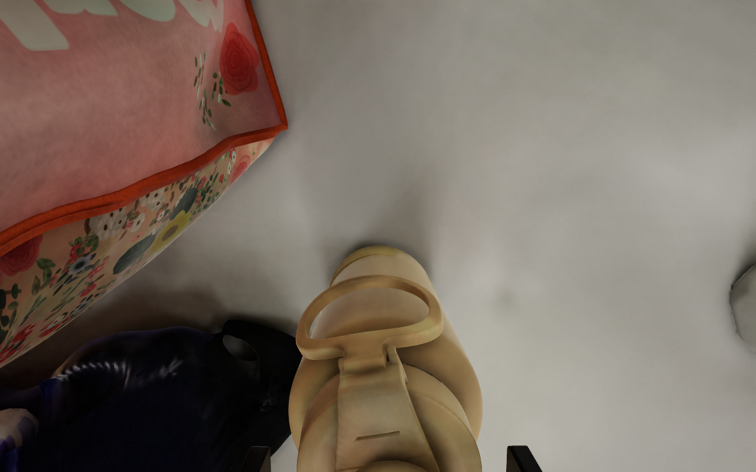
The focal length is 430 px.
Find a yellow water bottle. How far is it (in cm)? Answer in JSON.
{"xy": [397, 379], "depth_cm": 14.9}
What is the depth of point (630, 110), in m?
0.368
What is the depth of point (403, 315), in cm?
20.2
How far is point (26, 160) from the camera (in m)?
0.134
